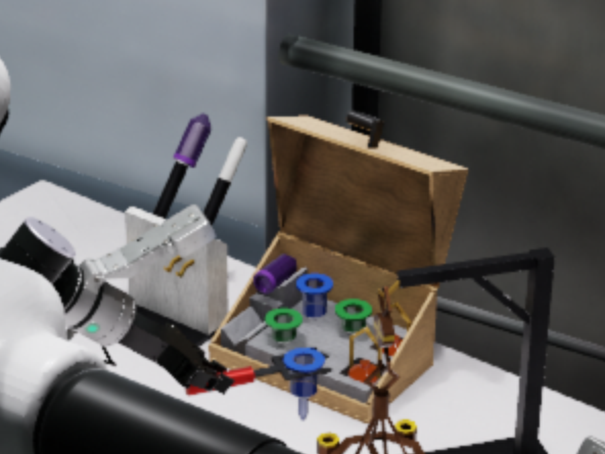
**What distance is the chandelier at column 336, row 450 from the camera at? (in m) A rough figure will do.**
2.1 m

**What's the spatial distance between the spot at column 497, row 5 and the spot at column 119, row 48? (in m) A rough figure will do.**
0.5 m

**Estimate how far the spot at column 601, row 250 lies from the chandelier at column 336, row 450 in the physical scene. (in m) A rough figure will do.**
0.7 m

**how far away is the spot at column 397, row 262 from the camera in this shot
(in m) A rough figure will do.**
2.3 m

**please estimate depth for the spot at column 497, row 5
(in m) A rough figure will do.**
2.5 m

